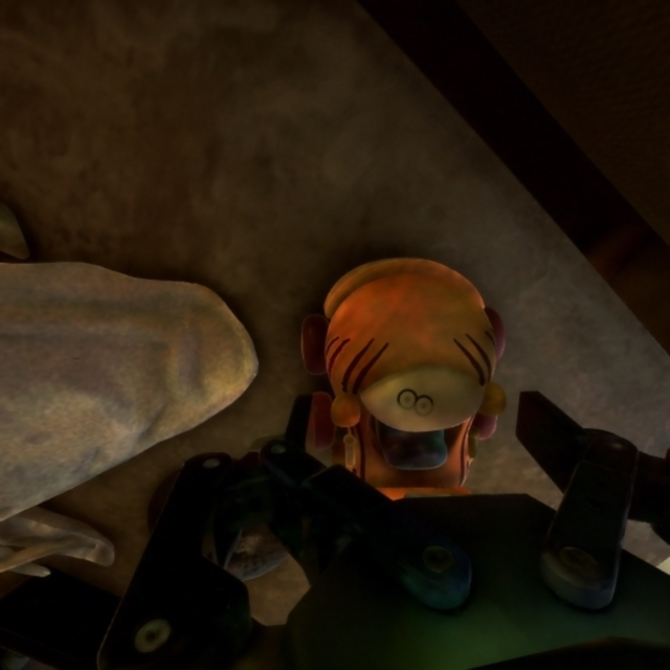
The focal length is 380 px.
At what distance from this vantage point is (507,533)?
8.4cm

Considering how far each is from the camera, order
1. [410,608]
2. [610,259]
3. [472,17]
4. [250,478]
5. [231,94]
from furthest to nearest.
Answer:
[610,259], [231,94], [472,17], [250,478], [410,608]

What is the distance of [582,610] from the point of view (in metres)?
0.07

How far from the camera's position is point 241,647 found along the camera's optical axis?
6.7 cm

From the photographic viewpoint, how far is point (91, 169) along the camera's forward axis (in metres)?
0.18

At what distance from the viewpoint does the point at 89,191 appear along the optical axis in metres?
0.18

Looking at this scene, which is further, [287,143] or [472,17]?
[287,143]

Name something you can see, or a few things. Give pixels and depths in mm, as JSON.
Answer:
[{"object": "white crumpled cloth", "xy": [80, 348], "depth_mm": 167}]

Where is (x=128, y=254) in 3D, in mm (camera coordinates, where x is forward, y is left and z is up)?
(189, 103, 40)

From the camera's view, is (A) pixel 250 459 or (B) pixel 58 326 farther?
(B) pixel 58 326

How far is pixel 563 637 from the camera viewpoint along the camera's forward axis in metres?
0.06

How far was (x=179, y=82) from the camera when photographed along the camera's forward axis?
16.8cm

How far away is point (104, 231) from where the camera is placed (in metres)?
0.18

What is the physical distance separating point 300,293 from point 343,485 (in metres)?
0.12

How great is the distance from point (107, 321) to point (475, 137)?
0.624 feet

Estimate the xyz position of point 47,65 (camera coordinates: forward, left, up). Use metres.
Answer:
(0.164, 0.124, 0.116)

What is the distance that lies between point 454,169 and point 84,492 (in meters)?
0.28

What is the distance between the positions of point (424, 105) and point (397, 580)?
186mm
